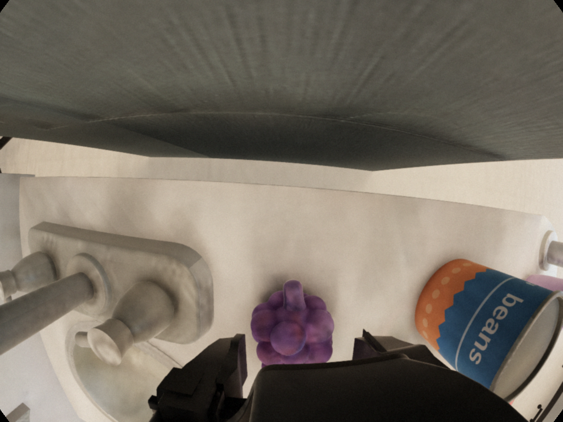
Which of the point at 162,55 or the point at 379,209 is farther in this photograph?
the point at 379,209

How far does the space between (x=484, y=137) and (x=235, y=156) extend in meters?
0.49

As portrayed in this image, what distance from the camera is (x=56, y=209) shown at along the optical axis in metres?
0.12

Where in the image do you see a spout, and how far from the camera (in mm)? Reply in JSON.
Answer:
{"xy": [39, 315], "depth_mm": 58}

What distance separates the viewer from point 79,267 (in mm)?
102

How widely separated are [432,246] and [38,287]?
0.834 ft

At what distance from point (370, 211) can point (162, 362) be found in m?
0.17

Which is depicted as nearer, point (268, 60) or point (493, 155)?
point (268, 60)

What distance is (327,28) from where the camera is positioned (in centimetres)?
6.2

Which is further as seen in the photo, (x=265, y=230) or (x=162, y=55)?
(x=265, y=230)

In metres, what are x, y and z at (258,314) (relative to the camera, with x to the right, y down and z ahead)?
(-0.010, 0.047, 0.102)

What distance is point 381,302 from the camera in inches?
4.97

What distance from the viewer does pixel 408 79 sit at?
8.8cm

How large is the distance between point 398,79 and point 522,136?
12.1 centimetres

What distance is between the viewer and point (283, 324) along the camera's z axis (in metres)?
0.09

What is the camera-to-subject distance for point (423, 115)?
128mm

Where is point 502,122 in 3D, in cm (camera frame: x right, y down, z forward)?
(13.9, -5.6, 9.6)

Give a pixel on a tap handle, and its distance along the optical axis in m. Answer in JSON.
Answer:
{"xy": [131, 324], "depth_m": 0.077}

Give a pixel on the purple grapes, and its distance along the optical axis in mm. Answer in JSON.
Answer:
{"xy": [293, 337], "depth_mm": 87}

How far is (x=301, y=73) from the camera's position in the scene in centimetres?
10.1
